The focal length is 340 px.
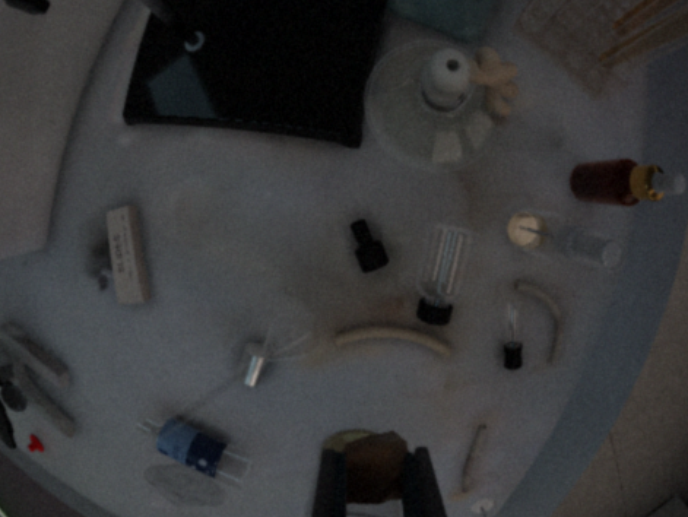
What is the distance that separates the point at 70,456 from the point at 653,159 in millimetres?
774

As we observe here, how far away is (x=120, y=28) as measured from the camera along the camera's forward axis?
0.207 m

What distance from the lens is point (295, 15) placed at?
18.8 cm

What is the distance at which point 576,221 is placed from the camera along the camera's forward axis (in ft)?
0.690

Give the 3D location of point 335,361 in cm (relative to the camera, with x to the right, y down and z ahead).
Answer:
(-0.7, 7.7, 24.5)

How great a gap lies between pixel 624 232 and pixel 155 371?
1.385 ft

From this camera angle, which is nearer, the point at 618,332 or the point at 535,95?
the point at 535,95

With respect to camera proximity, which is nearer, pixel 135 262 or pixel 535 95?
pixel 535 95

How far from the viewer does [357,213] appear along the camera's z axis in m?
0.223

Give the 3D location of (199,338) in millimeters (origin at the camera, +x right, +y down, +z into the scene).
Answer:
(-117, 64, 252)

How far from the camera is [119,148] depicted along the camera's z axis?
228mm

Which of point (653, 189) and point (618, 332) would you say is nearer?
point (653, 189)

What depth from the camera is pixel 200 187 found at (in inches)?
9.00

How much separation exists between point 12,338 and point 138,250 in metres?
0.261

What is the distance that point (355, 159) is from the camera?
0.217 m

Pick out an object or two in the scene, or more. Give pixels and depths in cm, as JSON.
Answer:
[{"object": "black dropper cap", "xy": [371, 257], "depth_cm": 20.8}, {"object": "clear glass container", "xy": [474, 121], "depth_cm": 15.3}, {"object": "black base stand", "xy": [278, 28], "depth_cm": 19.0}, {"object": "small flat cardboard box", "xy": [129, 257], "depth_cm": 23.1}, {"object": "off-white rounded stopper", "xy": [446, 70], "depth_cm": 11.2}]

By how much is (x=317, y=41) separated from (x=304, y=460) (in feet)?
1.104

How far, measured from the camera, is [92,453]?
308mm
